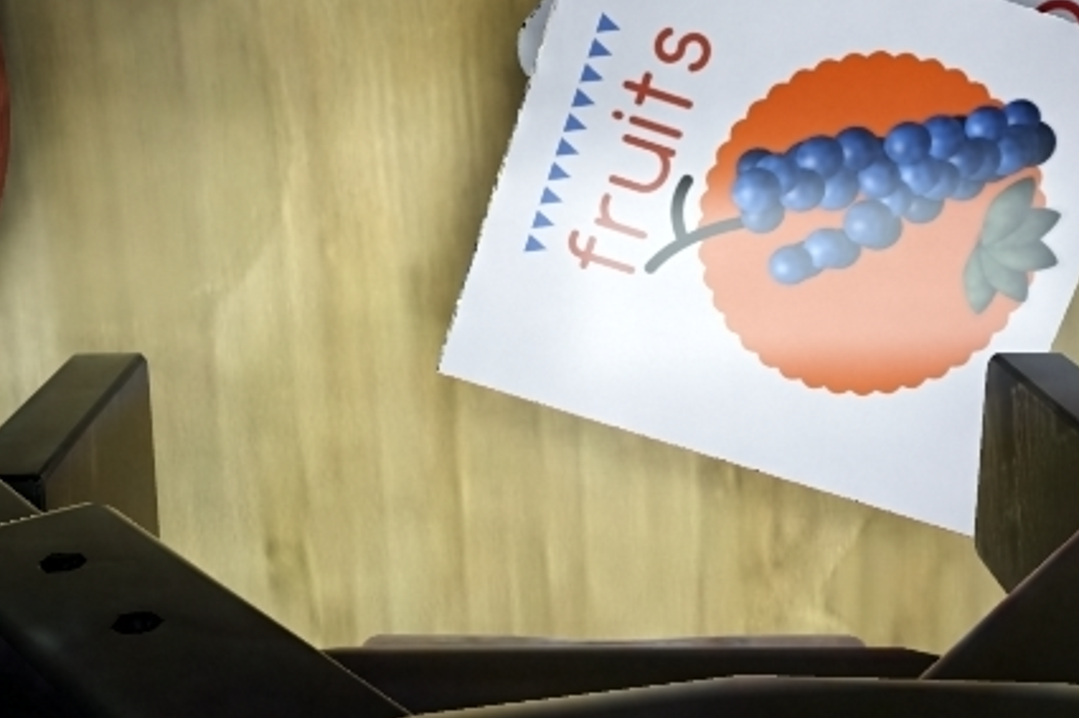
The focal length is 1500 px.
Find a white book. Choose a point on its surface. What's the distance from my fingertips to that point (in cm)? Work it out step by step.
Where the fingertips would meet: at (563, 410), depth ≈ 16.0 cm
White book: at (834, 318), depth ≈ 25.8 cm
Ahead = object depth - fingertip depth = 25.8 - 16.0 = 9.8 cm
Right of the fingertips ≈ 5.0 cm
Down from the fingertips ≈ -1.0 cm
Distance = √(ahead² + right² + down²) = √(9.8² + 5.0² + (-1.0)²) = 11.0 cm
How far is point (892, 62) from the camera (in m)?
0.25
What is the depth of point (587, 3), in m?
0.25
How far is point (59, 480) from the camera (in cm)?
11.6
